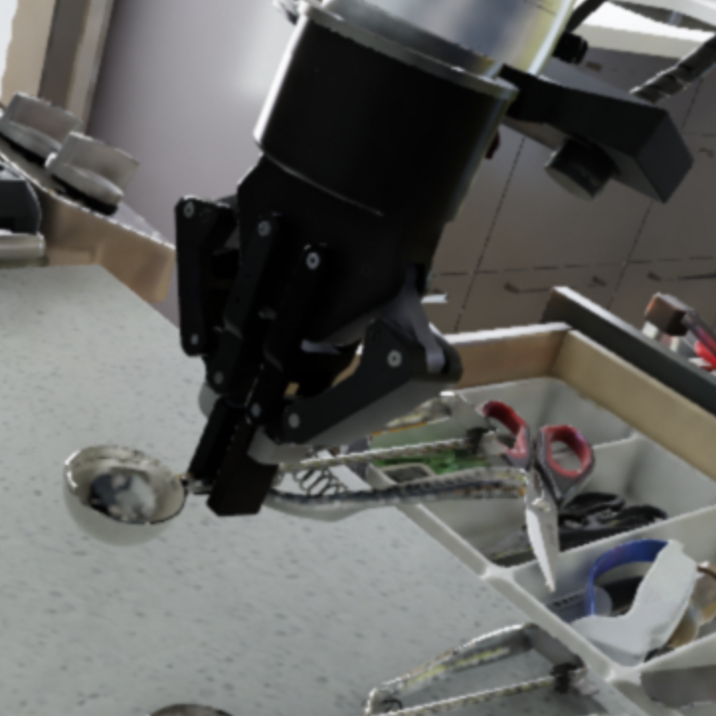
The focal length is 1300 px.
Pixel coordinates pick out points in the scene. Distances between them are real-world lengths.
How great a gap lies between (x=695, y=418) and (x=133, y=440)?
0.56 metres

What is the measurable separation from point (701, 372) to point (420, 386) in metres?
0.66

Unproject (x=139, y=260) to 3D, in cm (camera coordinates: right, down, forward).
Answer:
(-13.3, -5.9, 78.5)

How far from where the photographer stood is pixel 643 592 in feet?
2.72

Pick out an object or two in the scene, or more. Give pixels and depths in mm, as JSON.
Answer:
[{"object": "metal utensil", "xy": [347, 501], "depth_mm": 488}, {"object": "open drawer", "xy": [618, 378], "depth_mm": 1055}]

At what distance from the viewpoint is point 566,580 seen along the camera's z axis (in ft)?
2.77

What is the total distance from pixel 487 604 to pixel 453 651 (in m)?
0.07

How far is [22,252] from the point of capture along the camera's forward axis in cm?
70.7

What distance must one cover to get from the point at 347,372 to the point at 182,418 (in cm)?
31.3

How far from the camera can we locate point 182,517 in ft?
1.76

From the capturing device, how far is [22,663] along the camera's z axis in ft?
1.41

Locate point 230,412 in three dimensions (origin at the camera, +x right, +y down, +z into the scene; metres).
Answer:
(-0.045, 0.019, 0.461)

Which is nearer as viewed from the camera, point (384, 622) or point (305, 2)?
point (305, 2)

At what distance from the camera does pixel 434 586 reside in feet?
1.79

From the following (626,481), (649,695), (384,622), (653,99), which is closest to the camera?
(384,622)

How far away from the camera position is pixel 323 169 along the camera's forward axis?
0.40 metres

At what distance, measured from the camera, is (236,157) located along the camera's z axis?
218.5 centimetres

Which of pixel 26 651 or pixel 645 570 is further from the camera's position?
pixel 645 570
